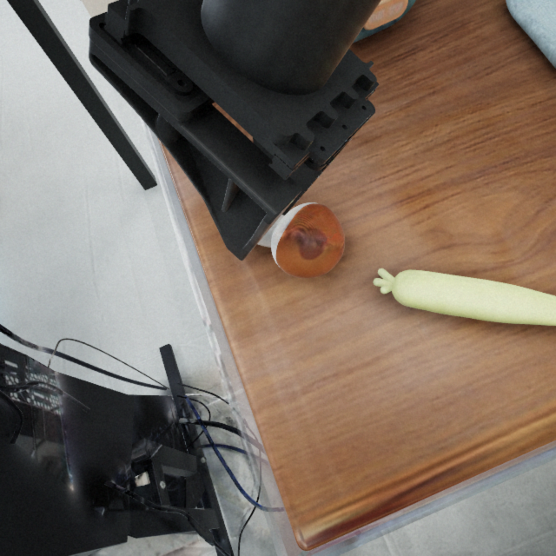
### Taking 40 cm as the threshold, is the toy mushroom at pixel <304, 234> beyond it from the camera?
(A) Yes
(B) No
B

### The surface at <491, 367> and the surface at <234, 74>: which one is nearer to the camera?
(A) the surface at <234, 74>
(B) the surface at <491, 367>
A

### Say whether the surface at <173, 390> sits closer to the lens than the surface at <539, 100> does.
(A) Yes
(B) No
B

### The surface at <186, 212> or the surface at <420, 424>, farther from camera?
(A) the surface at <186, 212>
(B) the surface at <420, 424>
A

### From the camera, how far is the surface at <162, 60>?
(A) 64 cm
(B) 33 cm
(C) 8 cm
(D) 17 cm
D

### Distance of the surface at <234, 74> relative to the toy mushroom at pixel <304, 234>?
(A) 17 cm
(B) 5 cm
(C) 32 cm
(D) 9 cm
D

